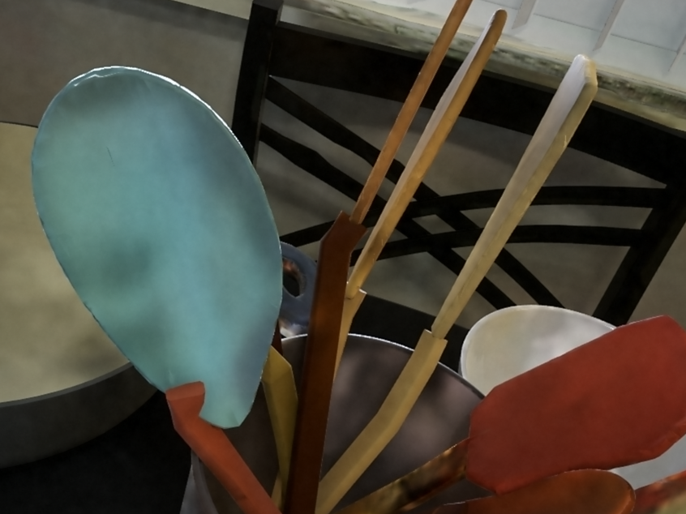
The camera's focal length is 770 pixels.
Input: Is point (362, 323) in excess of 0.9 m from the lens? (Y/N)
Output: N
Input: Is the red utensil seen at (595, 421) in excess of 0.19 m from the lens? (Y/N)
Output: Y
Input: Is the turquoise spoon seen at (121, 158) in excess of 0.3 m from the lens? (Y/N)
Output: N
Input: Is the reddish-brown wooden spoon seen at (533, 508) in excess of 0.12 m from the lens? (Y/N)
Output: Y
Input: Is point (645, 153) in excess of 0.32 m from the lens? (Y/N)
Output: Y
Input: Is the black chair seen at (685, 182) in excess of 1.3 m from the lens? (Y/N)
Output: N
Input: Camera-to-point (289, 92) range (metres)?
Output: 0.748 m
